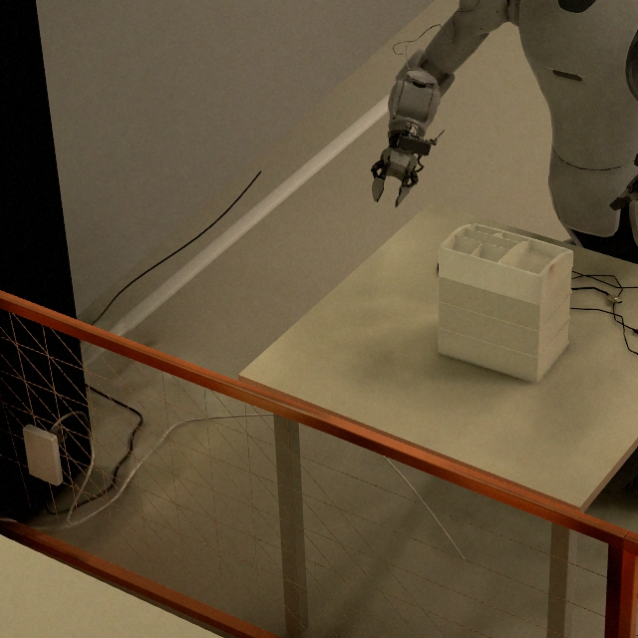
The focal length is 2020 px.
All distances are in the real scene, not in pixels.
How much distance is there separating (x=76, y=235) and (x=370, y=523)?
4.109ft

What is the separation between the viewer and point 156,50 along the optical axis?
5673 mm

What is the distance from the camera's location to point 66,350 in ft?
16.08

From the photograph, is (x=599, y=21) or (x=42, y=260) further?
(x=42, y=260)

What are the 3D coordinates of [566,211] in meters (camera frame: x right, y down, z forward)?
(0.565, -0.244, 4.614)

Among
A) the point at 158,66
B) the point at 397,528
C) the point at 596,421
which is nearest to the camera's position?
the point at 596,421

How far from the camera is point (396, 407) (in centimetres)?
409.3

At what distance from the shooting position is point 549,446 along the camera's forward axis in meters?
3.98

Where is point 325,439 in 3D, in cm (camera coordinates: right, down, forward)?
(1.7, 31.0, 521.2)

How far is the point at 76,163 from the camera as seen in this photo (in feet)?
17.98

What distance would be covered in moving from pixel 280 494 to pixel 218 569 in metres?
0.50

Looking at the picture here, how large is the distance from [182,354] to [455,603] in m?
1.21

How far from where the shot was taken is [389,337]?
4.29m

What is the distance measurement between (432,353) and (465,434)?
0.904ft

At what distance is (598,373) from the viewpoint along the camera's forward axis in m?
4.16

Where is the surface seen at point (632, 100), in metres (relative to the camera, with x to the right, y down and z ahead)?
(0.677, -0.472, 4.366)

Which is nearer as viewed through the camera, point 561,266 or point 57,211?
point 561,266

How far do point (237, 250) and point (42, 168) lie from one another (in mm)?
1399

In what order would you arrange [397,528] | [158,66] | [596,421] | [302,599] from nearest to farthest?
[596,421], [302,599], [397,528], [158,66]

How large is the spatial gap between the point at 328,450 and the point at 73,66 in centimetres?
121.9

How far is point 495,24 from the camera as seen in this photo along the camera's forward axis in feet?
14.54

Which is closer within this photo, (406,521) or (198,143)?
(406,521)

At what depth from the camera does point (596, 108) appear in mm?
4374
